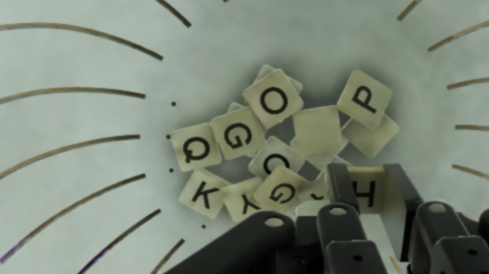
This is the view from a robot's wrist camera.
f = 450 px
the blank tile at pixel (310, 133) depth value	0.19 metres
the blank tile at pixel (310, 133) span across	0.02 metres
